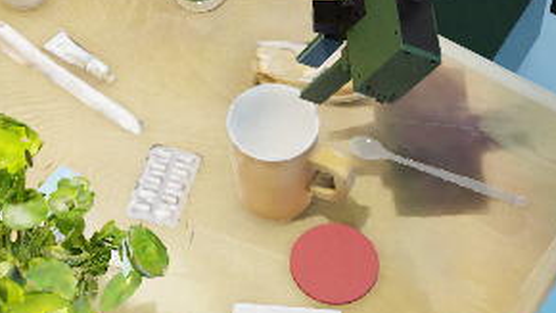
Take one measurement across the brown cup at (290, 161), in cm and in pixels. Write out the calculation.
Real span: about 13.8 cm
Edge pixels: (265, 84), (306, 207)
Apparent span = sqrt((306 - 265)^2 + (207 - 84)^2) = 130 px
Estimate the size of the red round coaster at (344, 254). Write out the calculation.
Real span: about 8.8 cm
Edge pixels: (289, 264), (379, 264)
Apparent span = 379 - 289 = 90 px
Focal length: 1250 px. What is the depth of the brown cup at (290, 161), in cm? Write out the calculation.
Distance from the camera = focal length * real span / apparent span = 1250 * 13.8 / 130 = 132.7 cm
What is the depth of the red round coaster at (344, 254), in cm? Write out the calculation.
Distance from the camera = focal length * real span / apparent span = 1250 * 8.8 / 90 = 122.2 cm
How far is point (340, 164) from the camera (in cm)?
119.6
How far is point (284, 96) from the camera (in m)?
1.249
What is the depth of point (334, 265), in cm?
124.1
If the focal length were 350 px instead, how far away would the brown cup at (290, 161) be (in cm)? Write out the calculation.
Distance from the camera = focal length * real span / apparent span = 350 * 13.8 / 130 = 37.2 cm
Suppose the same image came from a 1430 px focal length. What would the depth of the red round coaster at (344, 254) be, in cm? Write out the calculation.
Distance from the camera = focal length * real span / apparent span = 1430 * 8.8 / 90 = 139.8 cm
